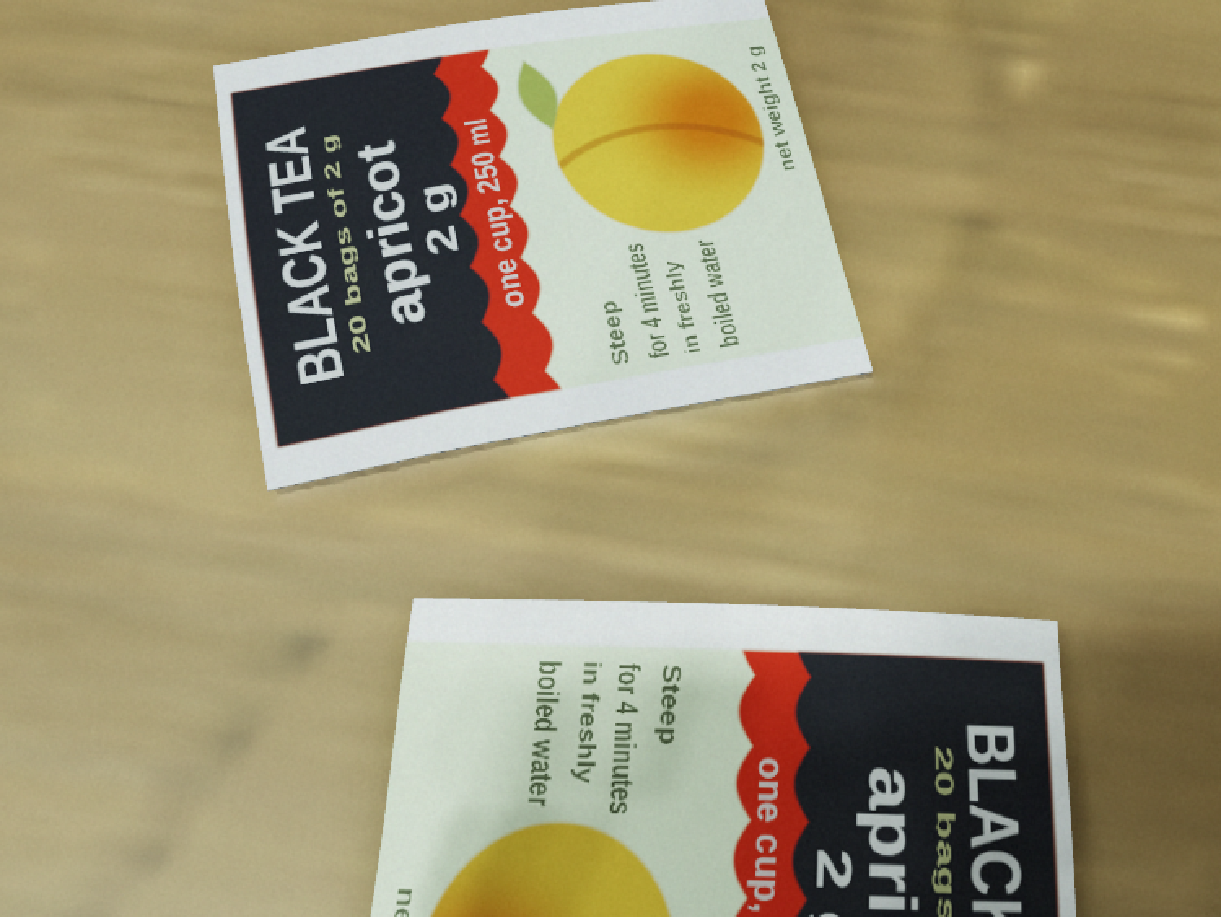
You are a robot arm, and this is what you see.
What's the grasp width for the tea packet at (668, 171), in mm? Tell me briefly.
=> Something like 66 millimetres.
